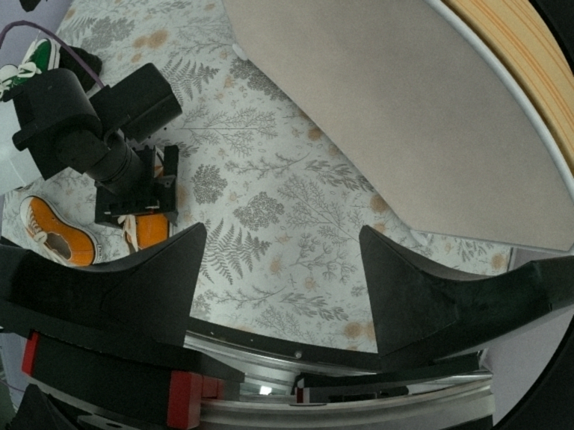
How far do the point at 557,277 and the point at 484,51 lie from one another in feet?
0.340

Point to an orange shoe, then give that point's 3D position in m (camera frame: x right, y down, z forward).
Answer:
(39, 215), at (-0.455, 0.001, 0.371)

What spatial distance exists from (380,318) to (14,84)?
54.7 centimetres

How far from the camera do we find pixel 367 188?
409 mm

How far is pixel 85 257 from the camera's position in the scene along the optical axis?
37.2 cm

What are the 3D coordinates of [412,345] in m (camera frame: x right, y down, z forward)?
(0.045, 0.047, 0.086)

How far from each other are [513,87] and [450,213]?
0.546ft

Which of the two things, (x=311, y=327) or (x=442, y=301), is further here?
(x=311, y=327)

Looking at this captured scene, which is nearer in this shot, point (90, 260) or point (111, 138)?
point (111, 138)

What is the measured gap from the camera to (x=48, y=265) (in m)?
0.044

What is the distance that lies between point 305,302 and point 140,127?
1.075 feet

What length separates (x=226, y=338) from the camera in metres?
0.425

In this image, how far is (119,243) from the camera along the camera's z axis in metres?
0.419

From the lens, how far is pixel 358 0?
0.123m

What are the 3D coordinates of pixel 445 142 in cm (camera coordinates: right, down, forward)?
(10.8, -5.0, 16.5)

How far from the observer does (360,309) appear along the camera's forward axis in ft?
1.339

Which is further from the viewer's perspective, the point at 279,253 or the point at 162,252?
the point at 279,253

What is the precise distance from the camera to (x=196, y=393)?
0.097ft
